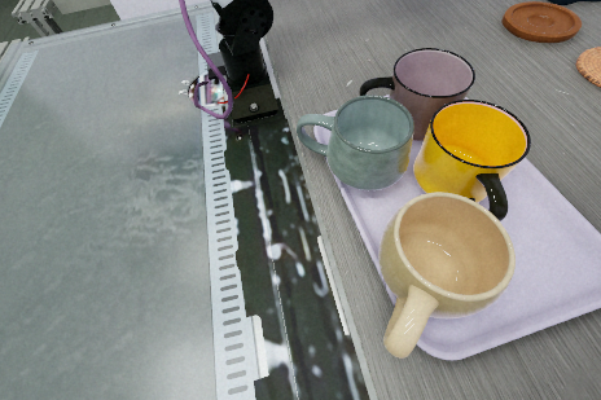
Operator: Give me the width of the grey-green cup at (x=356, y=152), please.
Robot: 9.8 centimetres
Operator: Tell me the distance between the grey-green cup at (x=356, y=152) and the brown coaster at (x=522, y=22).
Robot: 44.8 centimetres
Operator: Which sits further from the lens, the grey-green cup at (x=356, y=152) or the brown coaster at (x=522, y=22)?
Robot: the brown coaster
Operator: Give the 3D distance separating the yellow cup at (x=465, y=128) and the beige cup at (x=456, y=256).
Robot: 14.4 centimetres
